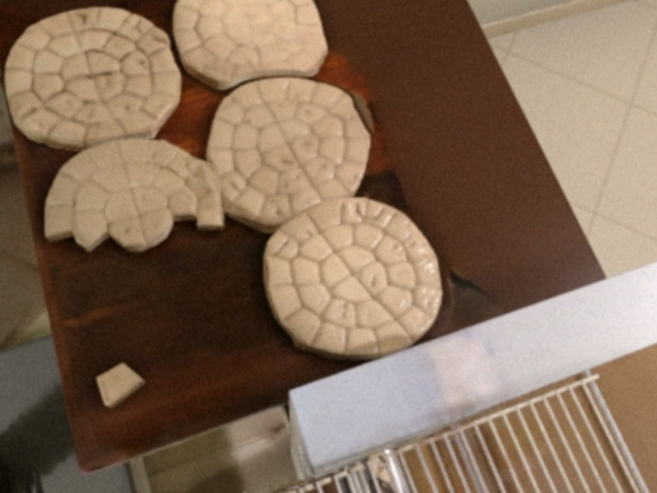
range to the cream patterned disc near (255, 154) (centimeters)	112.4
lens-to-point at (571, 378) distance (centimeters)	80.8
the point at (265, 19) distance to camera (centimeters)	121.9
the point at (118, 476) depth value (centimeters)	154.1
